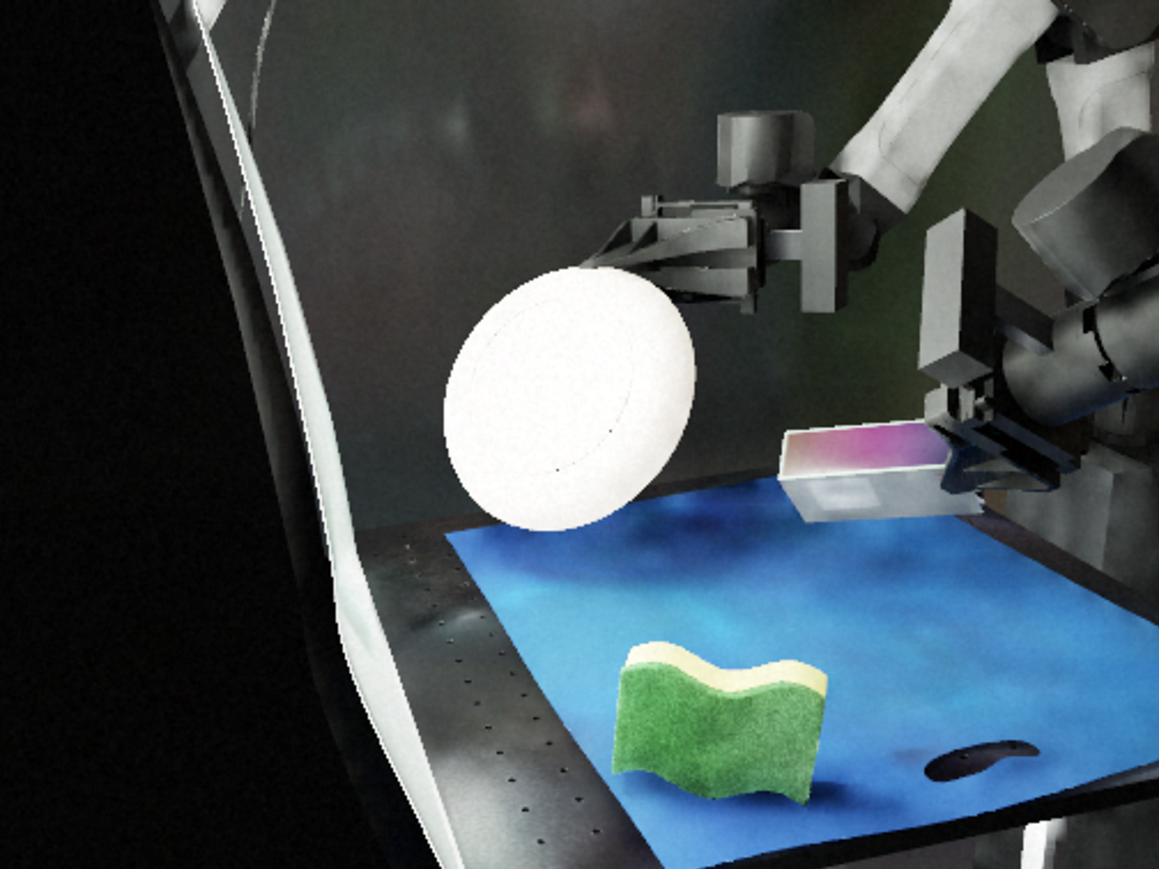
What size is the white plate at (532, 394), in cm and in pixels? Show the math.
Physical span ≈ 19.2 cm
Opposite edges: (471, 495), (668, 298)
Span in pixels = sqrt((668 - 471)^2 + (495 - 298)^2) = 279 px
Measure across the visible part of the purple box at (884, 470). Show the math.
Physical span ≈ 10.3 cm
Opposite edges: (779, 476), (944, 467)
Span in pixels = sqrt((944 - 779)^2 + (476 - 467)^2) = 165 px
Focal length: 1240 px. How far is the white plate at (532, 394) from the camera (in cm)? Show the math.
Distance from the camera = focal length * physical span / span in pixels = 1240 * 19.2 / 279 = 85.3 cm
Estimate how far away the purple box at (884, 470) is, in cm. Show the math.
Distance from the camera = focal length * physical span / span in pixels = 1240 * 10.3 / 165 = 77.4 cm
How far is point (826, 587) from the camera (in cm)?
88.1
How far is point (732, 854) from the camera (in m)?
0.616
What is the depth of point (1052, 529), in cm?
113.6
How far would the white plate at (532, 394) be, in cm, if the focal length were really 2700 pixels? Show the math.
Distance from the camera = focal length * physical span / span in pixels = 2700 * 19.2 / 279 = 185.8 cm
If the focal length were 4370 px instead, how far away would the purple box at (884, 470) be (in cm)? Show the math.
Distance from the camera = focal length * physical span / span in pixels = 4370 * 10.3 / 165 = 272.8 cm
